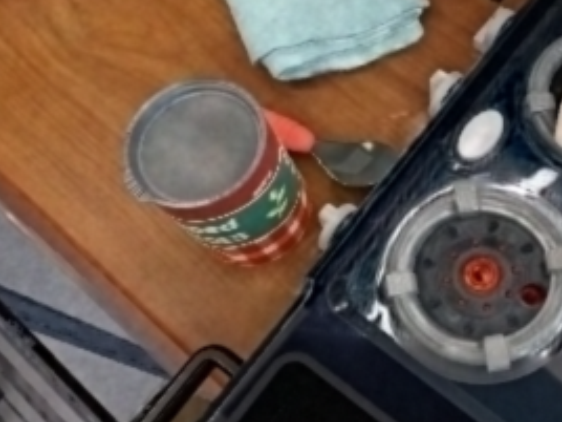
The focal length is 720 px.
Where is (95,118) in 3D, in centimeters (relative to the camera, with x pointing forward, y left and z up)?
(46.5, 10.6, 5.5)

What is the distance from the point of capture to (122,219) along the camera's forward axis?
0.43m

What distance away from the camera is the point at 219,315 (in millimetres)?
393

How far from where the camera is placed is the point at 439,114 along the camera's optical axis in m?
0.34

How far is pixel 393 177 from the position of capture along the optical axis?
336mm

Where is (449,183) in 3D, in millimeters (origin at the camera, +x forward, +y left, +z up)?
(329, -80, 13)

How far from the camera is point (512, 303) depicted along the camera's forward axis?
299mm

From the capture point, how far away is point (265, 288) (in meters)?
0.39

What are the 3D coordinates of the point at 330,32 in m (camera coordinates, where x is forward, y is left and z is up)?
(0.428, -0.031, 0.105)

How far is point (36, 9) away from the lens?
0.51 m

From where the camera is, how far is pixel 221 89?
0.35 meters

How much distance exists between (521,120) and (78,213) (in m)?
0.26

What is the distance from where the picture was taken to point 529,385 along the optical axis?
0.29 meters

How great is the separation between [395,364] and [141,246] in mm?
177
